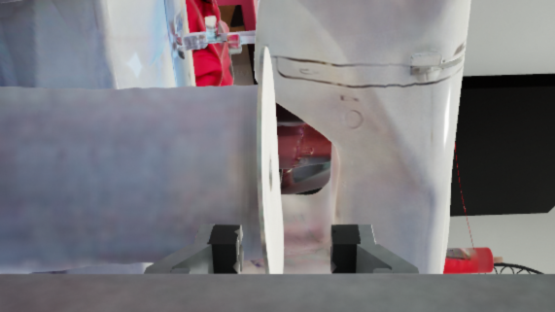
1. from the fingertips, is the spot at (199,9) under 0.67 meters away
Reply YES or NO.
YES
2. from the fingertips, is the spot at (427,93) under 0.1 meters away
Reply YES or NO.
NO
3. from the fingertips, is the spot at (20,109) under 0.08 meters away
Reply YES or NO.
NO
